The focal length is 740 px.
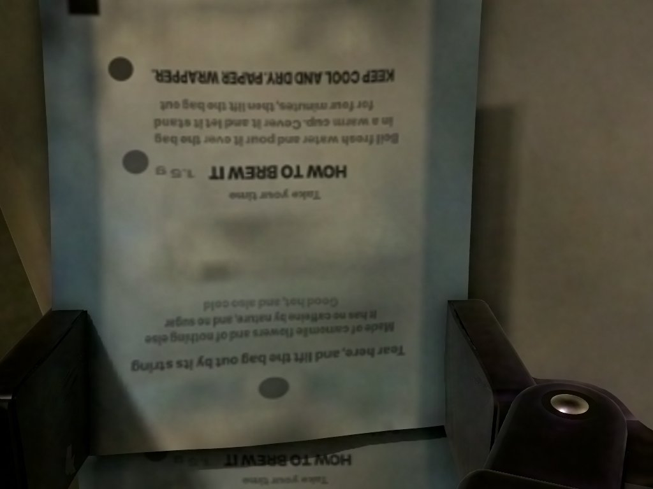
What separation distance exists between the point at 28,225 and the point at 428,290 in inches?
3.06

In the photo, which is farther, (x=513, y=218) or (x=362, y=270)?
(x=513, y=218)

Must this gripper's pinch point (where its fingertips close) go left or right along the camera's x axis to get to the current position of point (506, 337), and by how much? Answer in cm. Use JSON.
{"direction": "right", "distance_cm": 3.5}

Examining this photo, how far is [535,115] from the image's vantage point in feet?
0.447

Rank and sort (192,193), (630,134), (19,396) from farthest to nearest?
1. (630,134)
2. (192,193)
3. (19,396)

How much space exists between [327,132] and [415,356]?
0.039 meters

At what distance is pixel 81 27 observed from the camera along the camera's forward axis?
109 mm

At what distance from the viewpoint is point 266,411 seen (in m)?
0.119

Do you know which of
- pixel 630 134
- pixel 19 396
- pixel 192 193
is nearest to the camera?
pixel 19 396

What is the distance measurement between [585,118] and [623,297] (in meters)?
0.037

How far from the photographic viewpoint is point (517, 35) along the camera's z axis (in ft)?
0.434

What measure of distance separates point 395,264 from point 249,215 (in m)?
0.024

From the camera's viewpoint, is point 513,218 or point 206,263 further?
point 513,218

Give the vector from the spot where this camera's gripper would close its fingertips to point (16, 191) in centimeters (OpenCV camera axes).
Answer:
(-5.0, -2.7, 0.9)

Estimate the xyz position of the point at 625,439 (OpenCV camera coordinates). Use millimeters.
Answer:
(31, 20, 76)

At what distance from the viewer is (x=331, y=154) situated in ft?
0.373

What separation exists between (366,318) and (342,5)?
0.048m

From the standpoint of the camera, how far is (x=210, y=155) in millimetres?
112

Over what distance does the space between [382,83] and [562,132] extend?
0.142 feet

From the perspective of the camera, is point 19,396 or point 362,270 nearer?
point 19,396

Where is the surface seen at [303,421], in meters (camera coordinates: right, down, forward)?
(-0.004, 0.029, 0.119)

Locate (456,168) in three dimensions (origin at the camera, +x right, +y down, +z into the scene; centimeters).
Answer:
(2.1, -1.2, 11.7)

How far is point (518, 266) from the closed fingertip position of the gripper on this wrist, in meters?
0.050

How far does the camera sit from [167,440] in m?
0.117

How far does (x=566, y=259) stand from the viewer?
144mm

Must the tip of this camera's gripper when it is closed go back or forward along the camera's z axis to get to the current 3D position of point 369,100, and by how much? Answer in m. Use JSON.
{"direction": "back", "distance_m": 0.018}

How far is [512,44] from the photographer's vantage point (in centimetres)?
13.3
